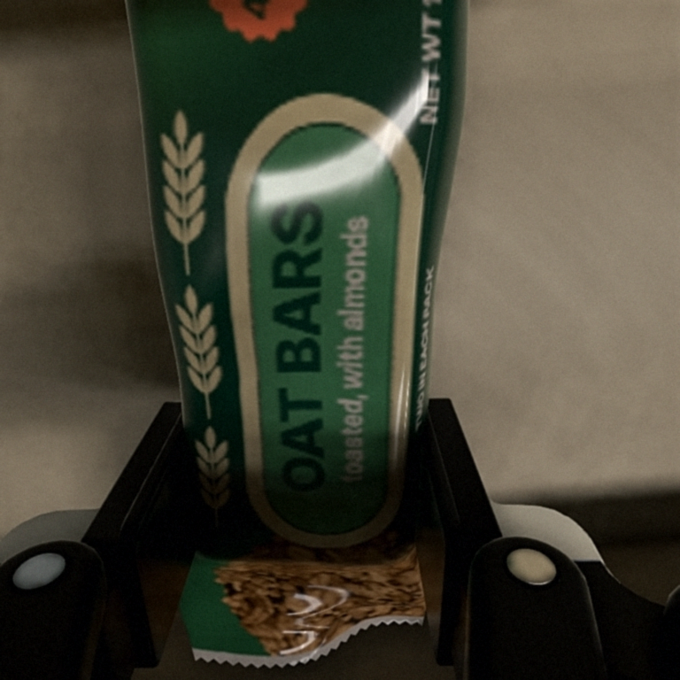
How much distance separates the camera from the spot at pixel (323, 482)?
84 mm.
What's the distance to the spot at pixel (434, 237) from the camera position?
74 mm.
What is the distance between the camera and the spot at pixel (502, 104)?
119 mm.
